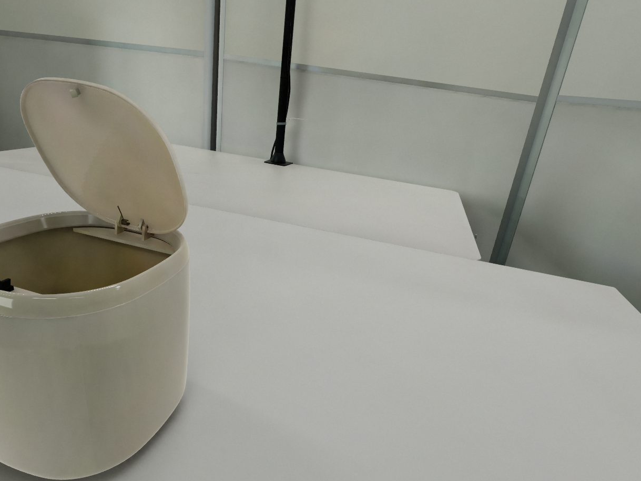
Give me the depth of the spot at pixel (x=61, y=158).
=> approximately 0.282 m
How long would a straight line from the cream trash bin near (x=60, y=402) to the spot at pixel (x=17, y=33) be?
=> approximately 1.746 m
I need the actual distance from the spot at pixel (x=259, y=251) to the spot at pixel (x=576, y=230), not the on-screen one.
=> approximately 0.935 m
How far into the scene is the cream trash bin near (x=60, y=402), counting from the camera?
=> approximately 0.217 m
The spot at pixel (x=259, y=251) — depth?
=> approximately 0.625 m
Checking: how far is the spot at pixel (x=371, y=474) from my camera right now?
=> approximately 0.284 m
